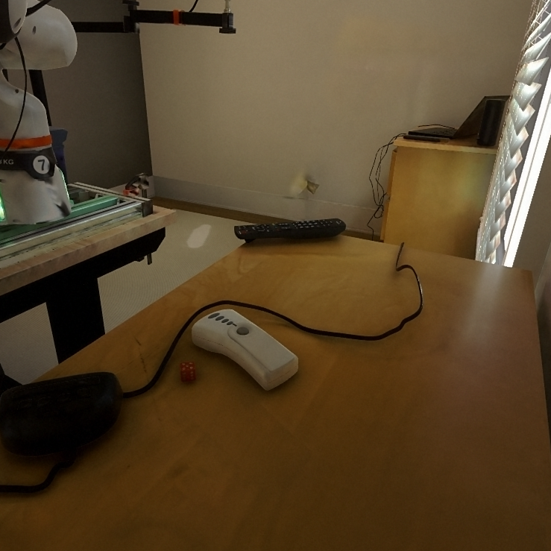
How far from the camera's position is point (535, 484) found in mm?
354

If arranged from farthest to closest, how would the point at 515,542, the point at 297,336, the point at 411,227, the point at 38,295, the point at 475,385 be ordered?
the point at 411,227
the point at 38,295
the point at 297,336
the point at 475,385
the point at 515,542

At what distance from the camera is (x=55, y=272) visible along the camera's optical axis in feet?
2.81

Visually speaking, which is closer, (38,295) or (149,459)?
(149,459)

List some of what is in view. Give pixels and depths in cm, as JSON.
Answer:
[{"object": "black tv remote", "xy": [250, 233], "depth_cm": 77.9}, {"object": "black cylinder", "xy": [495, 107], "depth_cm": 175.7}, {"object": "white remote", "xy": [270, 370], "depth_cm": 43.4}, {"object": "black cord", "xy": [291, 321], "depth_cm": 55.1}]

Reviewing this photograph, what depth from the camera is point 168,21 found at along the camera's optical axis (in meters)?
0.96

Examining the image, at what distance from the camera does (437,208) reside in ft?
6.36

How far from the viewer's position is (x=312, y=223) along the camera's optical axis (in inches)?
32.79

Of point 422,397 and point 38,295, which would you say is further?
point 38,295

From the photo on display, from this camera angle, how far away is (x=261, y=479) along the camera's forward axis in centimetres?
34.9

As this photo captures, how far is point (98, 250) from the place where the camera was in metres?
0.94

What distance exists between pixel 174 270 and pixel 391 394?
6.882 feet

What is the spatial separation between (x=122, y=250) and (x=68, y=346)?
0.799ft

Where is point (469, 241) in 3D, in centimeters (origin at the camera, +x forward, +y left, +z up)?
(193.5, -86.4, 15.3)

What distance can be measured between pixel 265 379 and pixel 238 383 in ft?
0.11

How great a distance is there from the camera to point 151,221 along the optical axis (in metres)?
1.06

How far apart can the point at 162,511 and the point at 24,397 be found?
153mm

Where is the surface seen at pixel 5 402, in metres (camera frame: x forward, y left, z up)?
(0.365, 0.228, -0.107)
